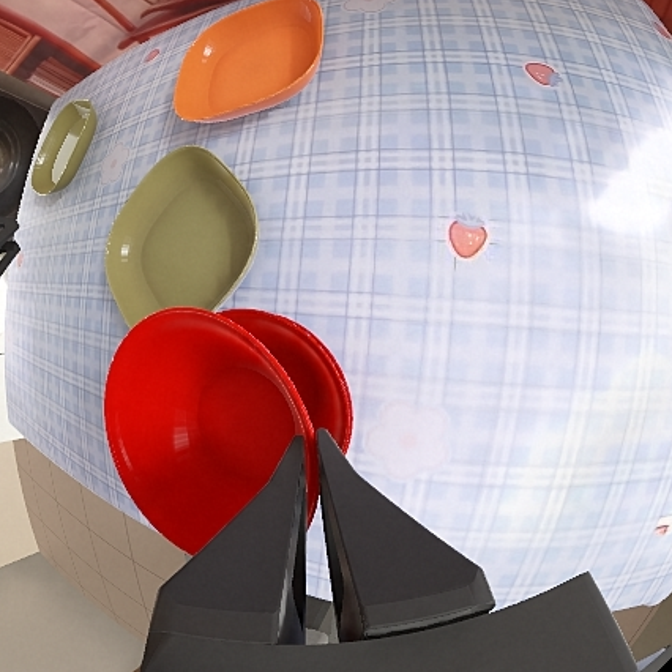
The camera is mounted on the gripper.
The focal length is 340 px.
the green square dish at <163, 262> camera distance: 25.5 cm
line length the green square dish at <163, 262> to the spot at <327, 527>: 25.1 cm
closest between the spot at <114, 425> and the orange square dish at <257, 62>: the spot at <114, 425>
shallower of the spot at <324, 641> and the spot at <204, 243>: the spot at <204, 243>
